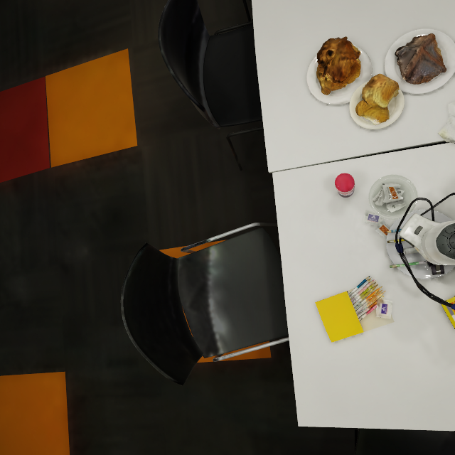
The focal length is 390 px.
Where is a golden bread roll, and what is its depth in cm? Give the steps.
Location: (382, 93)
Edges: (369, 80), (390, 100)
Span in the image = √((390 - 369)² + (100 - 80)²) = 29 px
Physical span ≈ 8.4 cm
Distance from the camera = focal length × physical span / span in the image = 390 × 8.4 / 29 = 113.0 cm
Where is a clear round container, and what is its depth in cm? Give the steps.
Location: (387, 190)
Edges: (377, 214), (406, 177)
Span in the image = √((406 - 377)² + (214 - 177)²) = 47 px
Physical span ≈ 12.5 cm
Distance from the camera = focal length × physical span / span in the image = 390 × 12.5 / 47 = 103.7 cm
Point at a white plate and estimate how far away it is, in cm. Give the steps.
Location: (389, 60)
Edges: (419, 29), (419, 93)
Span in the image = 93 - 29 = 64 px
Physical span ≈ 18.9 cm
Distance from the camera = focal length × physical span / span in the image = 390 × 18.9 / 64 = 115.2 cm
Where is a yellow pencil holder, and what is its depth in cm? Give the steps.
Location: (333, 315)
Edges: (347, 290), (361, 332)
Span in the image = √((361 - 347)² + (332 - 290)²) = 44 px
Physical span ≈ 12.0 cm
Distance from the camera = focal length × physical span / span in the image = 390 × 12.0 / 44 = 106.4 cm
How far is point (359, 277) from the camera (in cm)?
112.1
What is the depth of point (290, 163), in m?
1.211
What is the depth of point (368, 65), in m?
1.154
